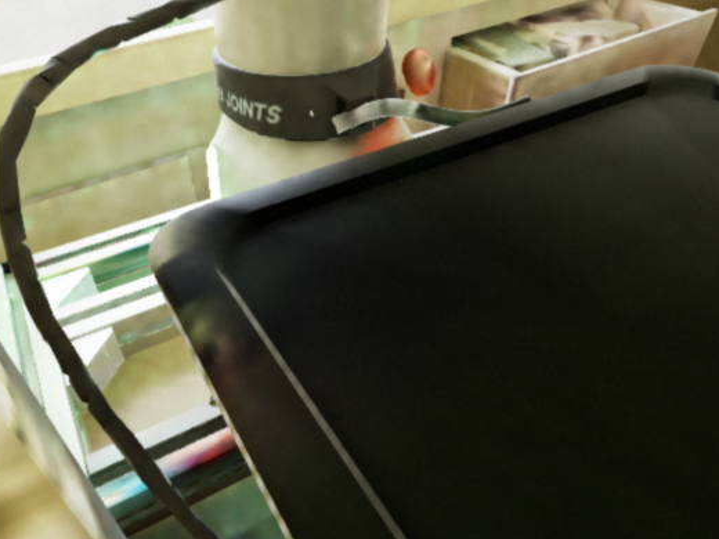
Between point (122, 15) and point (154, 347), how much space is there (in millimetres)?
886

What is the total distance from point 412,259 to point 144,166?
55.0cm

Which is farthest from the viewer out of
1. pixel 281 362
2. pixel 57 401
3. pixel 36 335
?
pixel 36 335

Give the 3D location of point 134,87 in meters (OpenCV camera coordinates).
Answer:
(-0.259, -0.209, 0.596)

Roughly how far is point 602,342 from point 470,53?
76.1cm

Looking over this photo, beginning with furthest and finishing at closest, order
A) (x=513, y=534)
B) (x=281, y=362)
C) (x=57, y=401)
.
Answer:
(x=57, y=401) → (x=281, y=362) → (x=513, y=534)

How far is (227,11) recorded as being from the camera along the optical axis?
1.003 ft

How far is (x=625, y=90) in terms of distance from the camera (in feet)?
1.07

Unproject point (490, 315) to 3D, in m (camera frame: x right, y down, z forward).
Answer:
(0.043, 0.016, 0.189)

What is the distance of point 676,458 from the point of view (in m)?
0.15

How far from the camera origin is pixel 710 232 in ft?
0.76

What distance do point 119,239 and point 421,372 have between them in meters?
0.35

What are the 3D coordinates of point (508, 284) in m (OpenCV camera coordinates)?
(0.053, 0.006, 0.202)

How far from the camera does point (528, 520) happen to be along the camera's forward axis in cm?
13.4

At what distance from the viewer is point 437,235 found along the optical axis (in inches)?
8.80

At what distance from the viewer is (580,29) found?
0.90m

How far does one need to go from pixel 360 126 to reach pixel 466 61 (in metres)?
0.58

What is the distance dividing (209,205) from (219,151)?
15.2 centimetres

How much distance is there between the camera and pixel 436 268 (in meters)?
0.21

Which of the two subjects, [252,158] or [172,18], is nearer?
[172,18]

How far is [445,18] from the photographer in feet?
2.72

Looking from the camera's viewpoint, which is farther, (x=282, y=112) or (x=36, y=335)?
(x=36, y=335)

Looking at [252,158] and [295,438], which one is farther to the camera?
[252,158]
